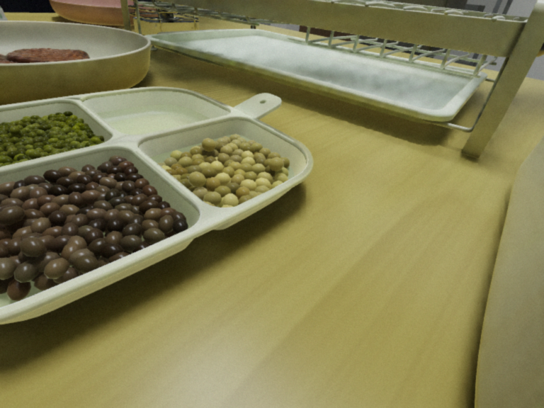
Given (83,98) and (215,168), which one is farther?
(83,98)

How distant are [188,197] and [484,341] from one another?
0.343 ft

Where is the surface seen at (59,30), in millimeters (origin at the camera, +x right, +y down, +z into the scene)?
(-246, -201, 350)

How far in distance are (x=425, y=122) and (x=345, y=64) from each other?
0.659 ft

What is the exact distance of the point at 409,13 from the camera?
20.1 centimetres

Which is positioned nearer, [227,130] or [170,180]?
[170,180]

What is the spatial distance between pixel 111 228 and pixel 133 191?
0.022 m

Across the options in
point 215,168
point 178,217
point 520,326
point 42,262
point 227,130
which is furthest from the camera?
point 227,130

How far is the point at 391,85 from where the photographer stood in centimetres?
32.3

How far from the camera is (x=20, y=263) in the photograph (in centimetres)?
9.5

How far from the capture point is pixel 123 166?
0.139 m

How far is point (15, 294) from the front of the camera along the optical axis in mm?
92

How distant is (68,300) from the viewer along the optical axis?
0.091 meters

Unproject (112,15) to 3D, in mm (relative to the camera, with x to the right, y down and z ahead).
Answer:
(-286, -340, 544)

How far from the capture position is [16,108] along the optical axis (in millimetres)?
178

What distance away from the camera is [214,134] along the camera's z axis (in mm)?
187

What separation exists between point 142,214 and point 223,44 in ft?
1.300
